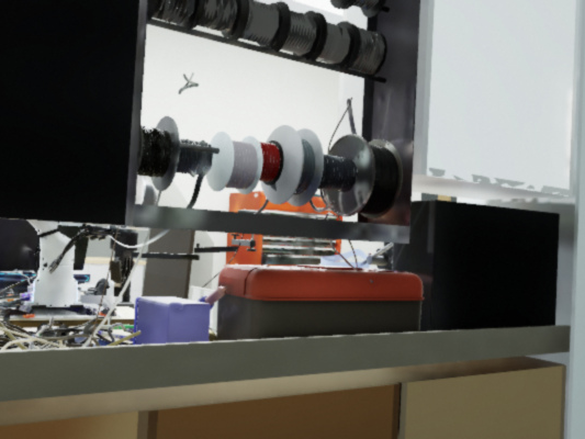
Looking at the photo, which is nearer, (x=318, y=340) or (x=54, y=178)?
(x=54, y=178)

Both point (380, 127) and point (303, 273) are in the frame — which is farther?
point (380, 127)

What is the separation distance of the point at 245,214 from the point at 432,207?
1.851ft

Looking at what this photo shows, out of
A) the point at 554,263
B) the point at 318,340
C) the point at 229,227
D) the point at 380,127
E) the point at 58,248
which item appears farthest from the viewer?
the point at 58,248

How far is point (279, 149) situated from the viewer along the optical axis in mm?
1364

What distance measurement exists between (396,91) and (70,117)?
803mm

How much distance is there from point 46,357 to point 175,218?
12.41 inches

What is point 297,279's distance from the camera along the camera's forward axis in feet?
4.333

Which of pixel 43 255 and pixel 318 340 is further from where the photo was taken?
pixel 43 255

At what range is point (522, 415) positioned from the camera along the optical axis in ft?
5.576

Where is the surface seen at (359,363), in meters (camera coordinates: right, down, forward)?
(0.147, 0.316, 1.374)

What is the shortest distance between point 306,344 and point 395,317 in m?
0.271

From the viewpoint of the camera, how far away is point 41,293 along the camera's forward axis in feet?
7.001

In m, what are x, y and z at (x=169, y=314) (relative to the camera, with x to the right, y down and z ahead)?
(-0.241, 0.186, 1.236)

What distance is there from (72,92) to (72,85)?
0.013 meters

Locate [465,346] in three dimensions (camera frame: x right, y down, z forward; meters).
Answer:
(0.432, 0.316, 1.563)

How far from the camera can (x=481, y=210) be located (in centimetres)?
165.1

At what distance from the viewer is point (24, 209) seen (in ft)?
3.301

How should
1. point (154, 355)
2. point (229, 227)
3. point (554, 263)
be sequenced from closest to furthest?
point (154, 355)
point (229, 227)
point (554, 263)

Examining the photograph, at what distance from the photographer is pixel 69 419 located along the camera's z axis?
41.05 inches

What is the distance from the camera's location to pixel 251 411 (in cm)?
123.4

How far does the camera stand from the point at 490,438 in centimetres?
162.4

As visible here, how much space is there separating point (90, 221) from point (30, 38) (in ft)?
1.009
